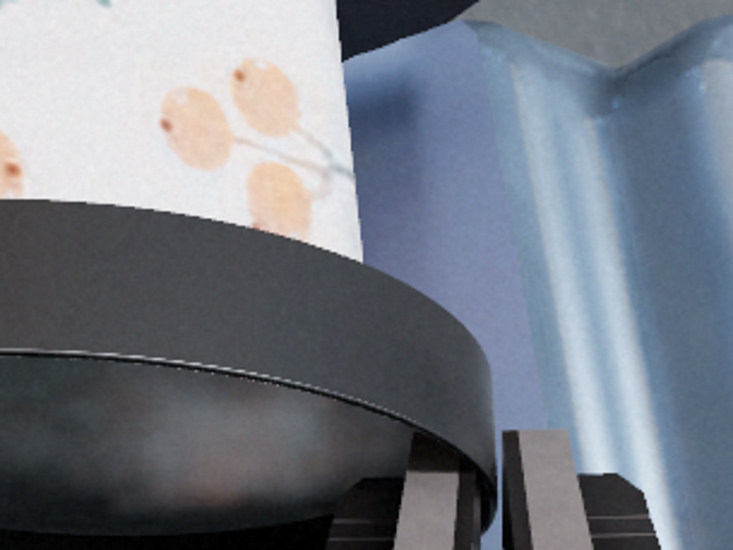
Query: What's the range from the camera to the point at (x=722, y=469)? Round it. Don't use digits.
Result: forty-seven centimetres
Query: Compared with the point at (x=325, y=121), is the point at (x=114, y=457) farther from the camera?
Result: no
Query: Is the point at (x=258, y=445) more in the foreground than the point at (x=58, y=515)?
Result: yes
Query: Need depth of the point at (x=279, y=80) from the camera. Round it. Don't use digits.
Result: thirty-eight centimetres
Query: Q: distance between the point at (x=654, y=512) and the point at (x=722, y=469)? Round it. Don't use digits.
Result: three centimetres
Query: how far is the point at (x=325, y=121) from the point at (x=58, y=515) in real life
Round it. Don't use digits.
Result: twenty-one centimetres
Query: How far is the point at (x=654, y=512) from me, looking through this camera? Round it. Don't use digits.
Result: forty-eight centimetres
